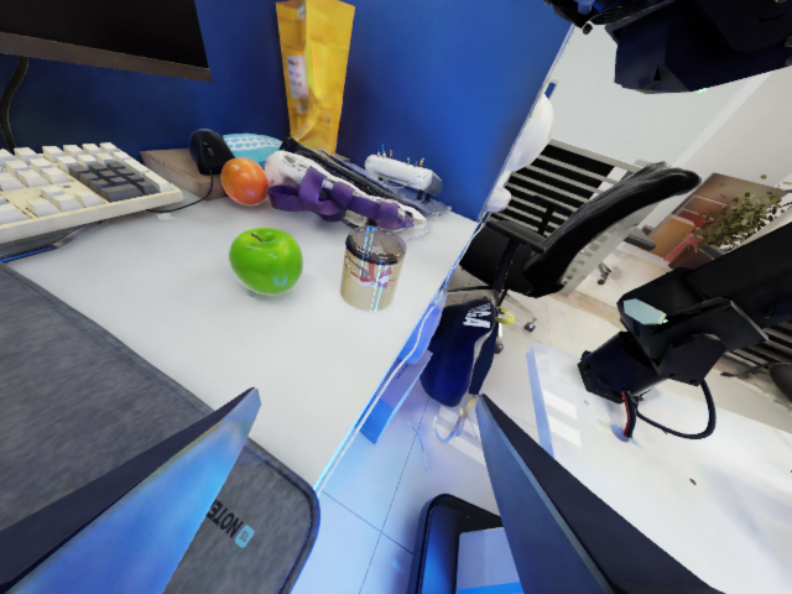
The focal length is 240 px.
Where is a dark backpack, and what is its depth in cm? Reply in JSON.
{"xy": [457, 333], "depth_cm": 82.7}
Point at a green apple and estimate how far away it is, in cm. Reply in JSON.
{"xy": [266, 274], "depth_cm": 26.2}
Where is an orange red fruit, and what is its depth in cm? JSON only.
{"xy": [251, 188], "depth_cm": 40.9}
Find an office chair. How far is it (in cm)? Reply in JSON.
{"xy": [490, 256], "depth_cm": 115.8}
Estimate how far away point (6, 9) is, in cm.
22.1
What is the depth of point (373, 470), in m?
0.803
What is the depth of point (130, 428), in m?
0.155
